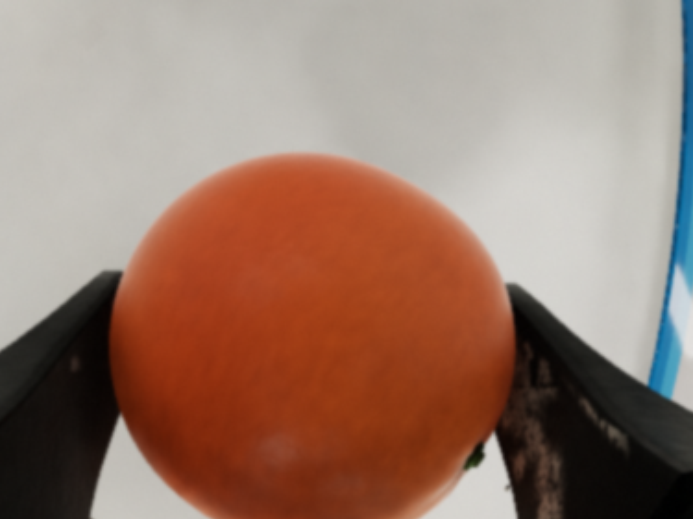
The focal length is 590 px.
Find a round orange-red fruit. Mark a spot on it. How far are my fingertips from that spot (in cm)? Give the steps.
Where the fingertips would meet: at (310, 314), depth ≈ 12.2 cm
Round orange-red fruit: at (270, 283), depth ≈ 8.0 cm
Forward = object depth - fingertip depth = 8.0 - 12.2 = -4.2 cm
Right of the fingertips ≈ -0.8 cm
Down from the fingertips ≈ -0.9 cm
Distance = √(forward² + right² + down²) = √((-4.2)² + (-0.8)² + (-0.9)²) = 4.4 cm
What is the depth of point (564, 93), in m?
0.216
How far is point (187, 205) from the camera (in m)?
0.097
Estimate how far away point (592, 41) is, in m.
0.214
